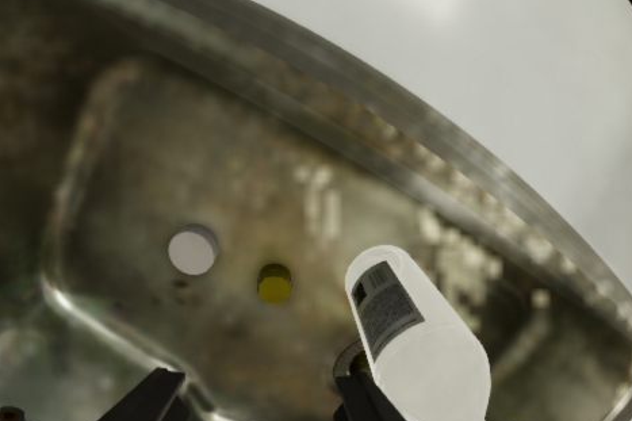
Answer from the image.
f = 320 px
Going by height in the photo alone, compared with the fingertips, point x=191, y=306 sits higher.
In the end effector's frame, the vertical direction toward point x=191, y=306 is down.
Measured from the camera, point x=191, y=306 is 28.7 cm away.
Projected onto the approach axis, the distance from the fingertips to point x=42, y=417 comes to 7.2 cm.
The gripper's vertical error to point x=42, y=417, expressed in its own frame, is 11.2 cm down.
